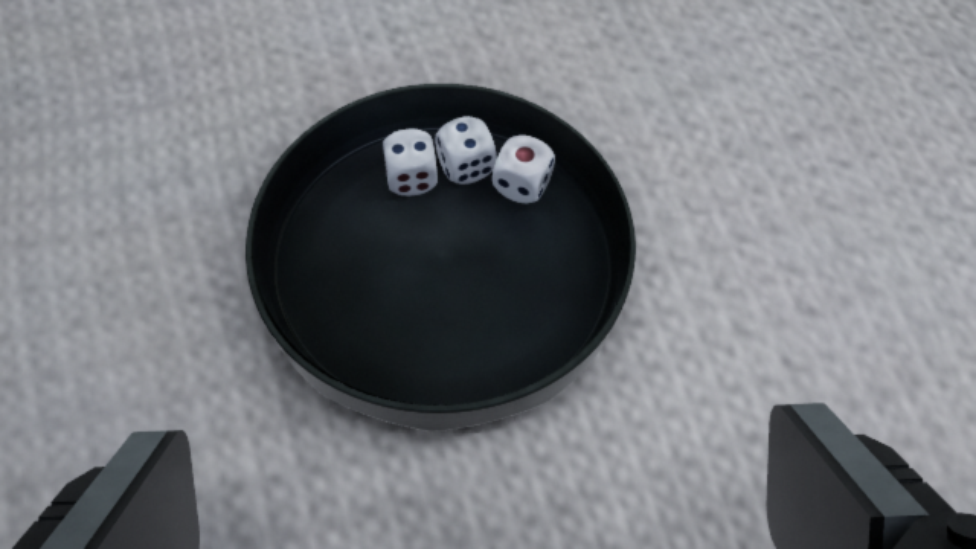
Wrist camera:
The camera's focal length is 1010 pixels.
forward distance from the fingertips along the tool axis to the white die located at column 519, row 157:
77 mm
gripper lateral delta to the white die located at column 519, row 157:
right by 10 mm
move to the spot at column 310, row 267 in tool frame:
left by 36 mm / up by 13 mm / forward by 70 mm
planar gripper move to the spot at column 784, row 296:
right by 70 mm / up by 5 mm
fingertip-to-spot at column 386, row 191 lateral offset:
left by 20 mm
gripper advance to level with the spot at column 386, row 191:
85 mm
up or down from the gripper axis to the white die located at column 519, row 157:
up
